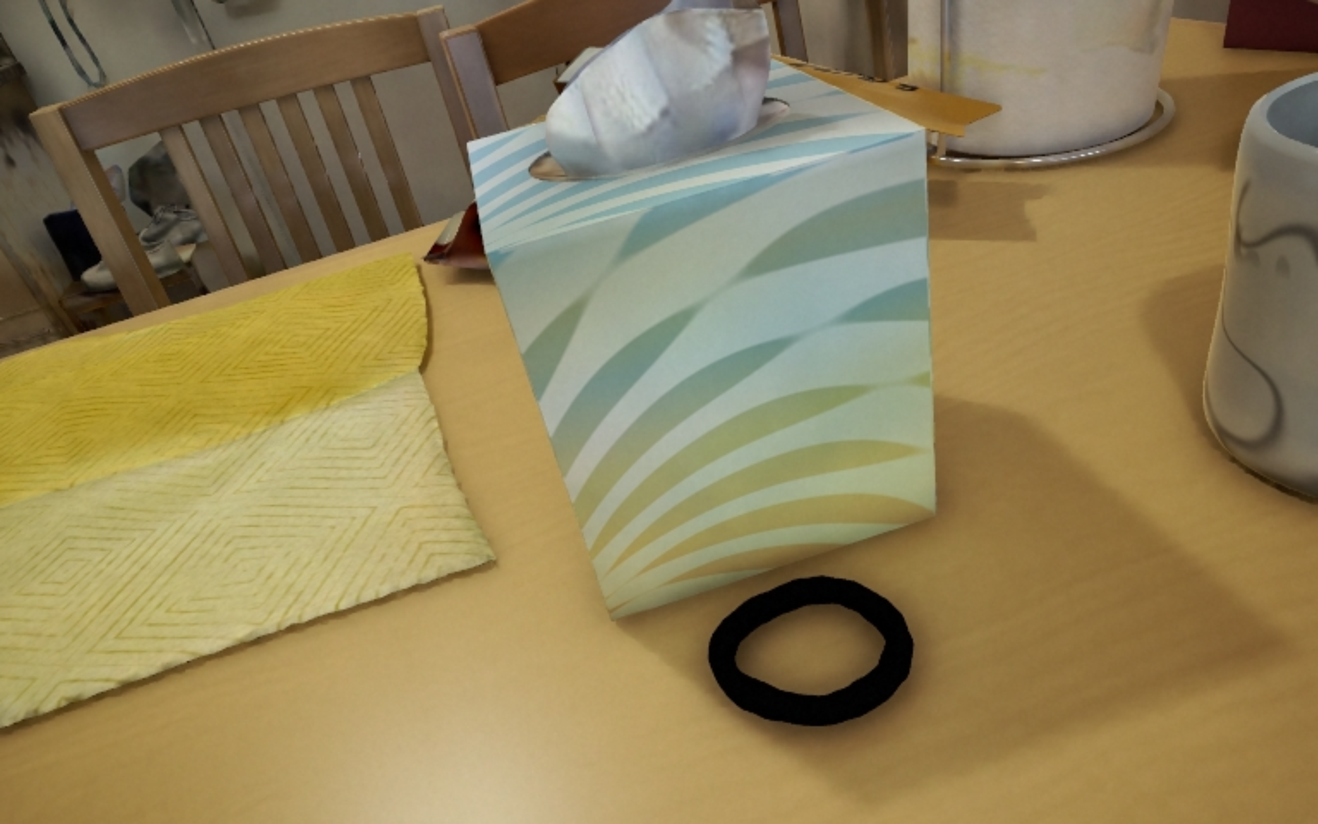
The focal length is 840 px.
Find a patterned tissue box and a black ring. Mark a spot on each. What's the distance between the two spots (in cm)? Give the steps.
Patterned tissue box: at (742, 224), depth ≈ 21.0 cm
Black ring: at (785, 596), depth ≈ 25.3 cm
Gap in the image plane ≈ 10.4 cm
Depth gap = 25.3 - 21.0 = 4.3 cm
Distance = sqrt(gap in the image plane^2 + depth gap^2) = sqrt(10.4^2 + 4.3^2) = 11.3 cm
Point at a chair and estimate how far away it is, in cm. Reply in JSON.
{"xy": [187, 98], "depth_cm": 98.7}
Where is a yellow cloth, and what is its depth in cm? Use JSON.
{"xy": [136, 529], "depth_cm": 36.4}
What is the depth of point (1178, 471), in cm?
27.4
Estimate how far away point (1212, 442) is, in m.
0.281
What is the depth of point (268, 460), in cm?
38.8
